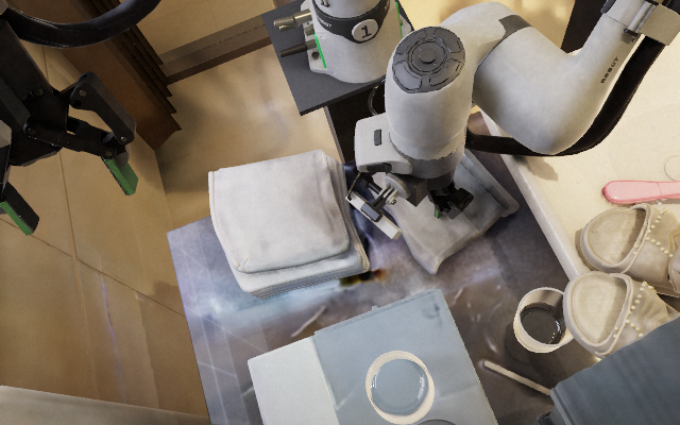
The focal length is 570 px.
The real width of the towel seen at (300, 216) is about 18.0 cm.
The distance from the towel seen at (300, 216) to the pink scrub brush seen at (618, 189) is 43.5 cm.
